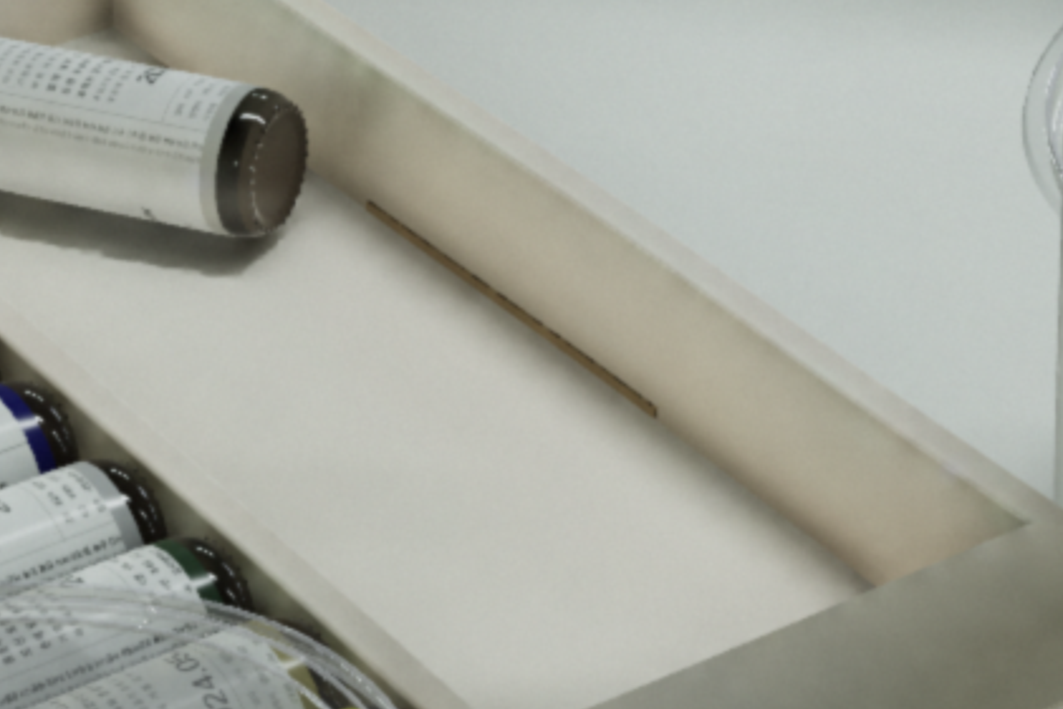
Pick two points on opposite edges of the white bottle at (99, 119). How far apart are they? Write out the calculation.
True size ≈ 2.4 cm
Endpoints: (82, 206), (112, 58)
Size in pixels = sqrt((112 - 82)^2 + (206 - 58)^2) = 151 px
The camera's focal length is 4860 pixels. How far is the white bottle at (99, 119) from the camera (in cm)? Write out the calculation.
Depth = focal length * true size / size in pixels = 4860 * 2.4 / 151 = 77.2 cm
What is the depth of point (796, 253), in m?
0.76
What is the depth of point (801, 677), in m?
0.61
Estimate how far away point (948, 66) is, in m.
0.80
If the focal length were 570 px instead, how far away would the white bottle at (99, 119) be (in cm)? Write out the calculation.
Depth = focal length * true size / size in pixels = 570 * 2.4 / 151 = 9.1 cm
